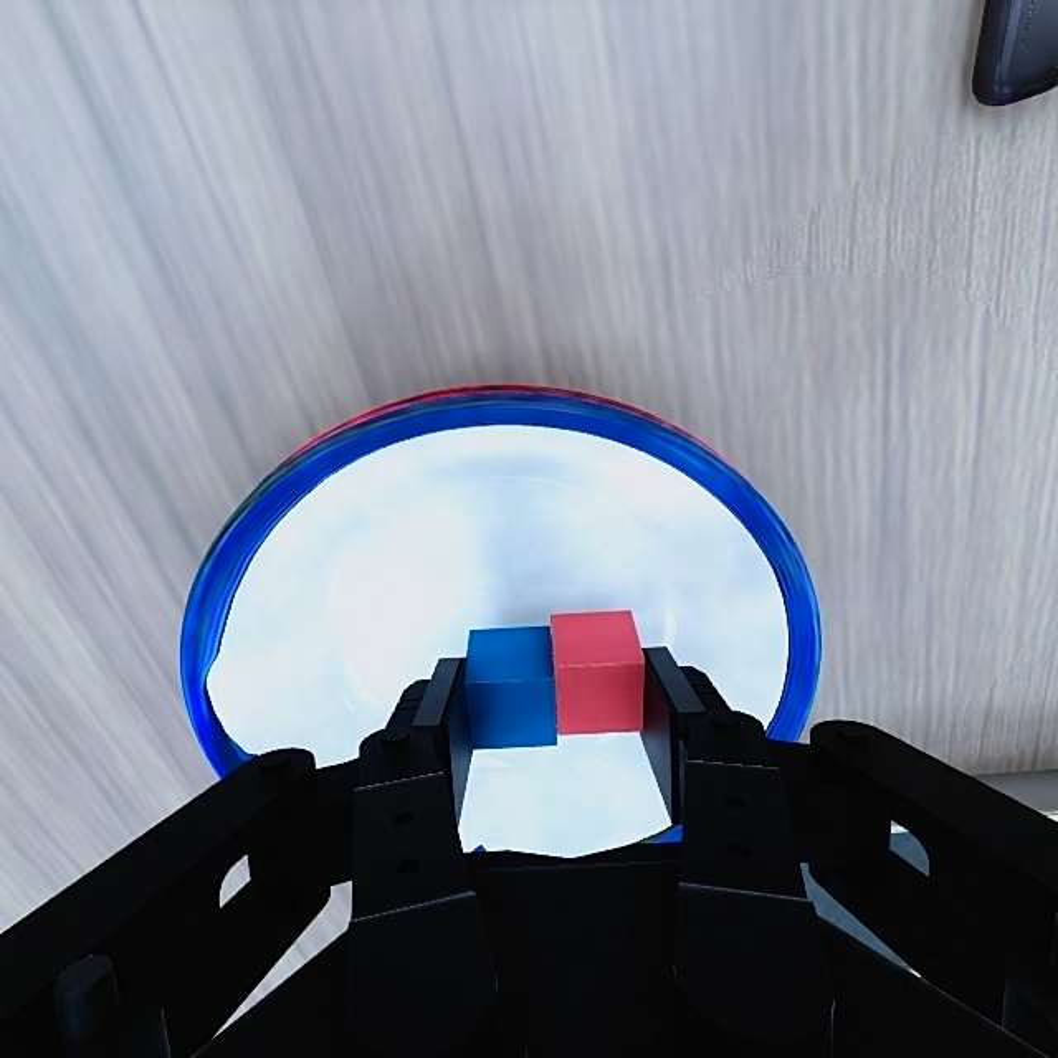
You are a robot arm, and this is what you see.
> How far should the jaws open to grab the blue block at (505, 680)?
0.8 inches.
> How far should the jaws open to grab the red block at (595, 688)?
0.8 inches.
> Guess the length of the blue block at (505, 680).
1.1 inches.
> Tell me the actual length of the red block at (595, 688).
1.1 inches.
